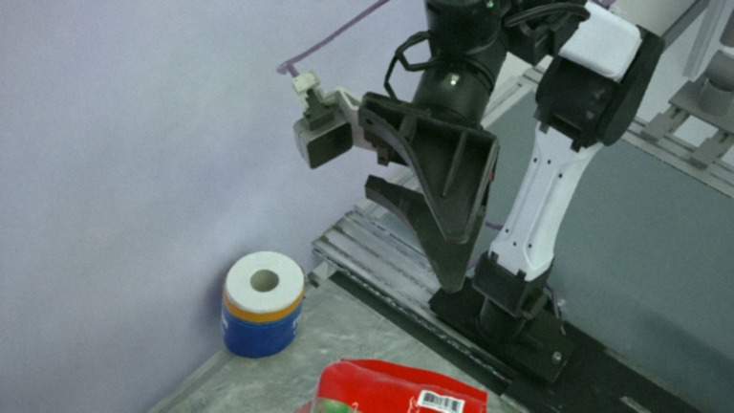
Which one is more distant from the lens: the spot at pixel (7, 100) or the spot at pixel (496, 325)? spot at pixel (496, 325)
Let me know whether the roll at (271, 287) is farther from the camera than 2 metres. no
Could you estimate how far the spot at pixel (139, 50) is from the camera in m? 0.923
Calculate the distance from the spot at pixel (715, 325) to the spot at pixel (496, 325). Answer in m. 0.331
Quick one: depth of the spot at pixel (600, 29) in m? 0.879
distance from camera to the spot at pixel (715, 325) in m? 1.315
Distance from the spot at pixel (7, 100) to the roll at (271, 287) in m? 0.463
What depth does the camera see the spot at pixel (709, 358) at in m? 1.274
